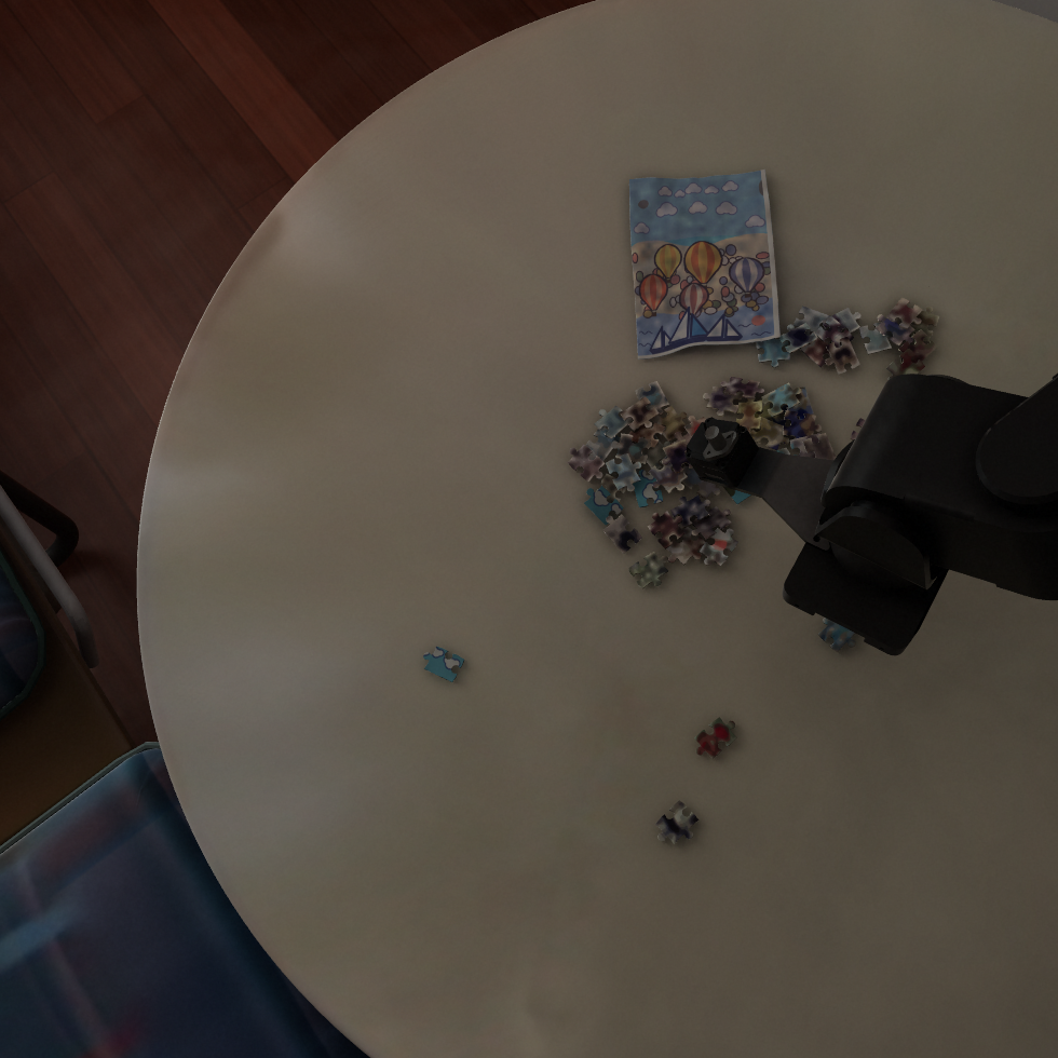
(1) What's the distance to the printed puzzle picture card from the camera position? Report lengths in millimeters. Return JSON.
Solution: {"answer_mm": 789}
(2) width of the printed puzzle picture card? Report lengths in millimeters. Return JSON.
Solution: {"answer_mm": 94}
